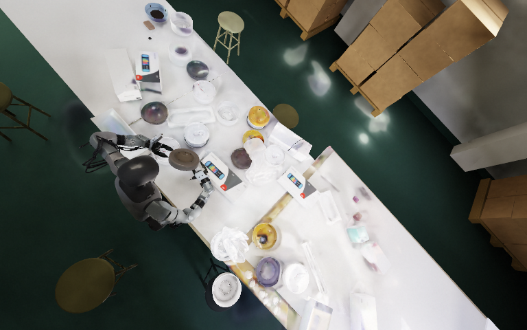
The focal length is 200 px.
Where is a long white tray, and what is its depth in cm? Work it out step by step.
Location: (200, 116)
Edges: (167, 119), (214, 114)
Size in pixels = √((214 − 167)² + (119 − 114)²) = 47 px
True size ≈ 32.9 cm
Depth = focal length × true size / size in pixels = 200 × 32.9 / 47 = 140.0 cm
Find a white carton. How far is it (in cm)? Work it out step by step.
Location: (129, 82)
Edges: (114, 48), (130, 100)
Size in pixels = √((130 − 114)² + (100 − 48)²) = 54 px
True size ≈ 36.3 cm
Depth = focal length × true size / size in pixels = 200 × 36.3 / 54 = 134.4 cm
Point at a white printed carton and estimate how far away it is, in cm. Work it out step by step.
Location: (224, 176)
Edges: (203, 159), (240, 195)
Size in pixels = √((240 − 203)² + (195 − 159)²) = 52 px
True size ≈ 34.5 cm
Depth = focal length × true size / size in pixels = 200 × 34.5 / 52 = 132.7 cm
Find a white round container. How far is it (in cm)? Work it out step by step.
Location: (177, 24)
Edges: (181, 11), (181, 35)
Size in pixels = 35 − 11 = 24 px
True size ≈ 20.1 cm
Depth = focal length × true size / size in pixels = 200 × 20.1 / 24 = 167.5 cm
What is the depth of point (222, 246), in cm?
128.3
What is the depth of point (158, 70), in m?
1.412
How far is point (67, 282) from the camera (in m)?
1.201
